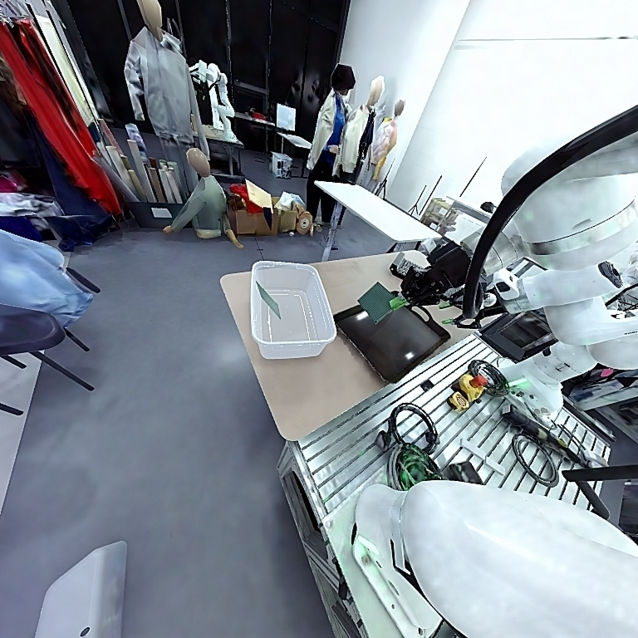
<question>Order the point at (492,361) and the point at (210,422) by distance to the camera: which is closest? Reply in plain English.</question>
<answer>That's the point at (492,361).</answer>
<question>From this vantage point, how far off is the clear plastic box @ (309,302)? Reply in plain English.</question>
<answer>Maybe 28.1 inches.</answer>
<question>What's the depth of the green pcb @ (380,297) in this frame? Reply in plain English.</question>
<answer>The green pcb @ (380,297) sits about 20.7 inches away.</answer>
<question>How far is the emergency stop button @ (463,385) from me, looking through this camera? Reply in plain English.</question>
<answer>The camera is 28.5 inches from the emergency stop button @ (463,385).</answer>
